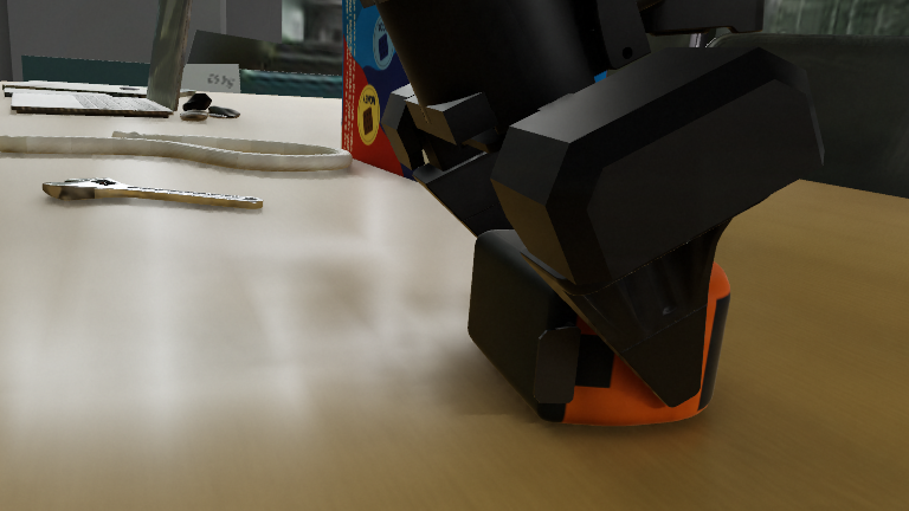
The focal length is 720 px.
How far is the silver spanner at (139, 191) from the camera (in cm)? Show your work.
True span ≈ 13.3 cm
Opposite edges: (42, 187), (250, 196)
Span in the image = √((250 − 42)² + (196 − 187)²) = 208 px
Depth = focal length × true span / span in the image = 720 × 13.3 / 208 = 46.0 cm
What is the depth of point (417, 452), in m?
0.20
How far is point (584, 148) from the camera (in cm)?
13.7
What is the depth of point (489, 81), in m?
0.19
